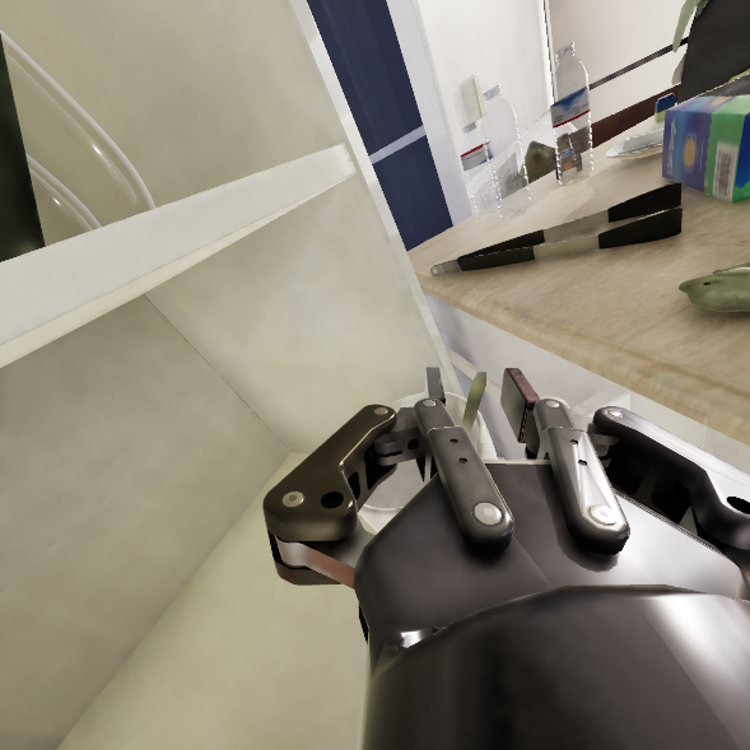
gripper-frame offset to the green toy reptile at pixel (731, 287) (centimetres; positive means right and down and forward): (+17.3, -3.9, +6.4)
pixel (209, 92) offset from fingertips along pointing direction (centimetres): 5.1
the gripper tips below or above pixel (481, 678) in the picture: above
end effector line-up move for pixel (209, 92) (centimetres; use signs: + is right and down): (-13.0, -13.0)
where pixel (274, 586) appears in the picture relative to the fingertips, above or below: below
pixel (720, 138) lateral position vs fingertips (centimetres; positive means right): +27.8
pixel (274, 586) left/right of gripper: left
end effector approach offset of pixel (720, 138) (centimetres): 26.1
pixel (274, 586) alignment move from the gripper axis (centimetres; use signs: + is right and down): (-15.3, +21.3)
